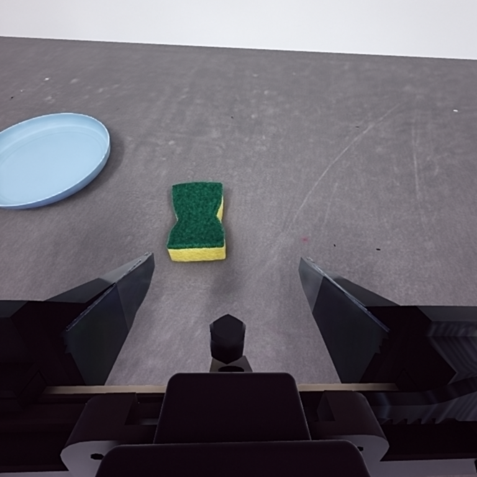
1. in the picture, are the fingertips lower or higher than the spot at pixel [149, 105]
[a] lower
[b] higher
a
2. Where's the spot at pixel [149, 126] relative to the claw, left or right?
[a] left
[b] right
a
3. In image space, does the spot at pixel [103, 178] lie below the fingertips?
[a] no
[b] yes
a
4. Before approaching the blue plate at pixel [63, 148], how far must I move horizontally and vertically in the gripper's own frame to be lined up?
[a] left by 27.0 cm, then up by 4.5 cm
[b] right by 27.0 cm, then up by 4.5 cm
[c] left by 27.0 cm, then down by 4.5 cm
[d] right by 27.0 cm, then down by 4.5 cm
a
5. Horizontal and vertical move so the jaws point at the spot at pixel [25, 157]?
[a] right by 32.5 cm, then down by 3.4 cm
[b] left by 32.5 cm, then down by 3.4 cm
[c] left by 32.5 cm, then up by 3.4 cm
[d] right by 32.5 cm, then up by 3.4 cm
c
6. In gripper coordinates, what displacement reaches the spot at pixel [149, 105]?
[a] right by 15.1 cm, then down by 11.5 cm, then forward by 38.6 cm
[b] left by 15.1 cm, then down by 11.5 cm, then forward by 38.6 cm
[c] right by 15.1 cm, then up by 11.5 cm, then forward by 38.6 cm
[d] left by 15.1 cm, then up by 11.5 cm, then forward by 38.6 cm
d
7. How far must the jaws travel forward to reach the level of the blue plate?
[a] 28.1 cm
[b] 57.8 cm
a
